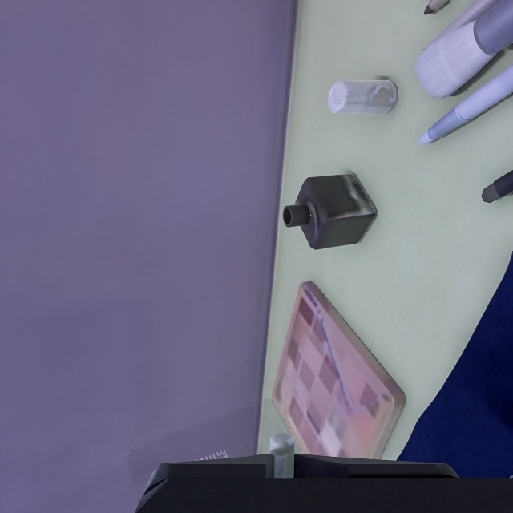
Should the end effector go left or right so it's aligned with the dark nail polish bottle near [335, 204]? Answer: Right, that's it.
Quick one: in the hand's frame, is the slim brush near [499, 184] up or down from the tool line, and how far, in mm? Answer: The gripper's vertical error to the slim brush near [499, 184], expressed in its own frame, is 94 mm up.
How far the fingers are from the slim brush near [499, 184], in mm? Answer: Roughly 128 mm.
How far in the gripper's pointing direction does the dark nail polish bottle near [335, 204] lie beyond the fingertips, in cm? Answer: The dark nail polish bottle near [335, 204] is 10.2 cm ahead.
